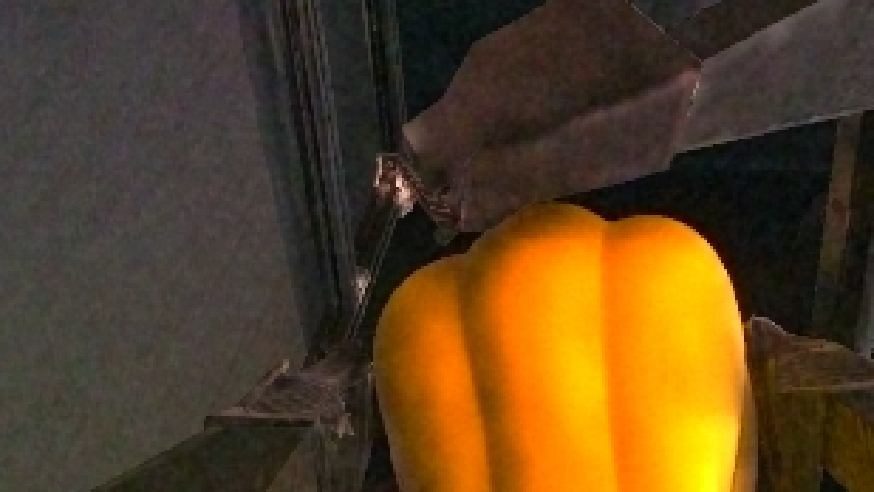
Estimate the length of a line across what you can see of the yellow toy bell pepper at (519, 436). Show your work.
Actual size ≈ 4.1 cm
Edges: (388, 443), (740, 426)
Size in the image = sqrt((740 - 388)^2 + (443 - 426)^2) = 352 px
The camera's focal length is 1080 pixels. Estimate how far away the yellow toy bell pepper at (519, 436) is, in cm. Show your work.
Depth = focal length * actual size / size in the image = 1080 * 4.1 / 352 = 12.6 cm
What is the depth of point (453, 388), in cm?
12.2
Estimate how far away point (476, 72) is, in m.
0.13
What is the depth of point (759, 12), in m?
0.12
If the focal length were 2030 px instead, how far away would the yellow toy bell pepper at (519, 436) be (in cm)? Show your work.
Depth = focal length * actual size / size in the image = 2030 * 4.1 / 352 = 23.6 cm
